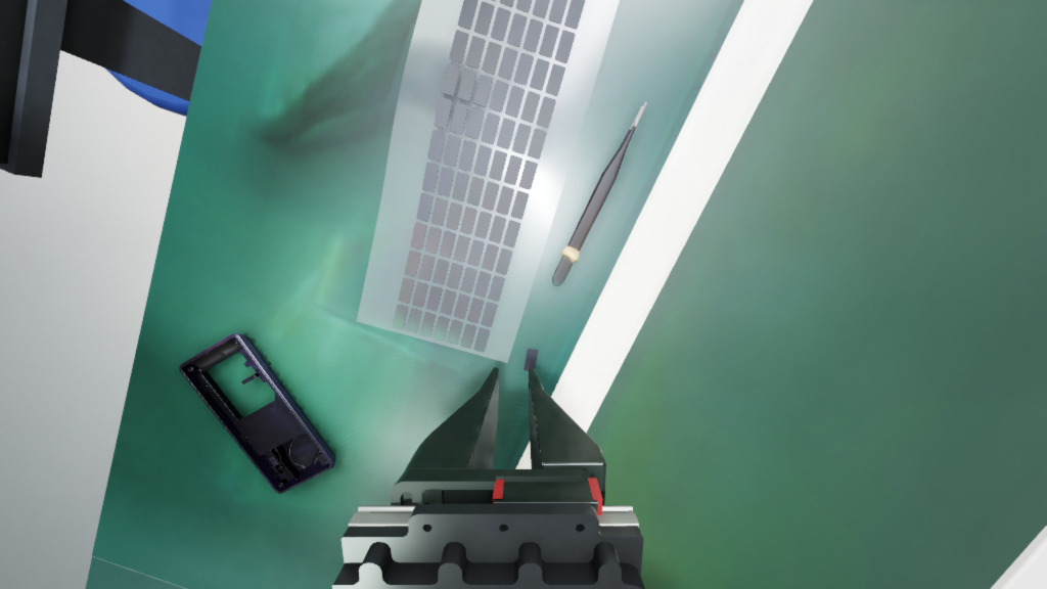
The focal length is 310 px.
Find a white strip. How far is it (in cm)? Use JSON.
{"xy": [676, 215], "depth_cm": 21.9}
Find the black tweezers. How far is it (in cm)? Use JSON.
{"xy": [596, 198], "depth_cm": 21.0}
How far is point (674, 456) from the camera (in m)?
0.257
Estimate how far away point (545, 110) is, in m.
0.203
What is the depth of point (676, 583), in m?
0.280
